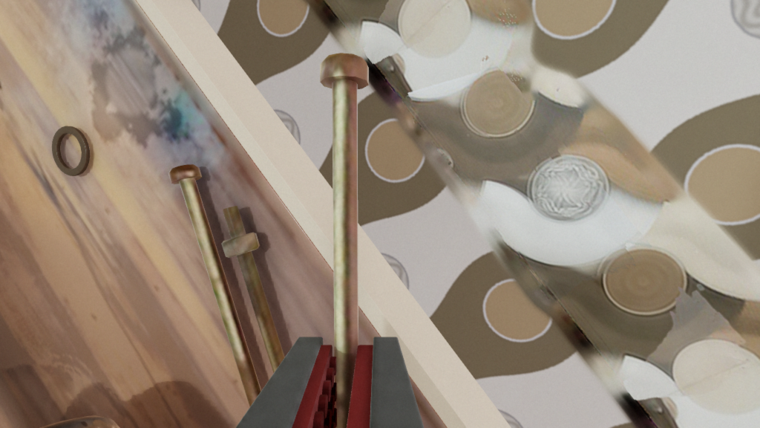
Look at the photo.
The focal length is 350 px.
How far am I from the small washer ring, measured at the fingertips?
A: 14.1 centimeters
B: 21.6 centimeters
A
